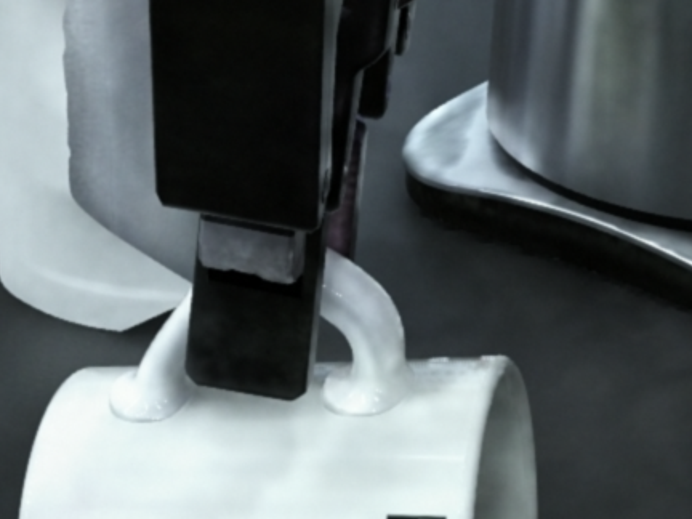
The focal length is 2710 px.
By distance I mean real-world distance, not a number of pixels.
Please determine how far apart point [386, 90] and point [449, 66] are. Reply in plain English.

The straight-line distance between point [386, 90] and point [449, 66] is 37.8 centimeters.

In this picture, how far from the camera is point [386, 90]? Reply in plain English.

Point [386, 90] appears at a camera distance of 49.4 centimeters.

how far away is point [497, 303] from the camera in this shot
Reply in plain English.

The picture puts point [497, 303] at a depth of 71.8 centimeters.

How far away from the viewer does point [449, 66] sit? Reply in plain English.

The estimated depth of point [449, 66] from the camera is 87.0 centimeters.

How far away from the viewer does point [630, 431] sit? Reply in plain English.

Relative to the camera, point [630, 431] sits at a depth of 65.5 centimeters.

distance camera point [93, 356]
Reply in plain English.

Along the camera's viewing axis, point [93, 356] is 69.4 centimeters out.

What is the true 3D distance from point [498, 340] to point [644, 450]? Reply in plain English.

The vector from point [498, 340] to point [644, 450] has a length of 6.6 centimeters.

